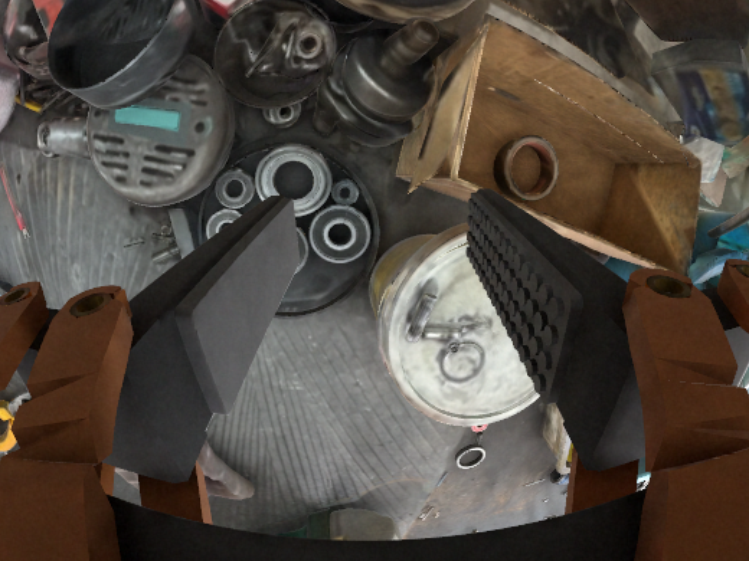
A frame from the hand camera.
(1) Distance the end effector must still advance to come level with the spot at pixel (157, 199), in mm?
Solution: 91 millimetres
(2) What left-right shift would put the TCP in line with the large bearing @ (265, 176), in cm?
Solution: Left by 7.6 centimetres
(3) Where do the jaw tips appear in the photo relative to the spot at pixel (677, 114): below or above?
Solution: Below
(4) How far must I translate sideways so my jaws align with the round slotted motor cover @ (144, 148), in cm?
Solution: Left by 14.5 centimetres
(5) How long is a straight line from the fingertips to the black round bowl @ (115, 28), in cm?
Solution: 23.4 centimetres
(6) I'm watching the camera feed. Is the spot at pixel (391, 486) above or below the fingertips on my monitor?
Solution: Below
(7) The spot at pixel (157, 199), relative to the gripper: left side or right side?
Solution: Left
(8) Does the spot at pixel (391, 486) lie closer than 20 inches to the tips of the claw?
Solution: Yep
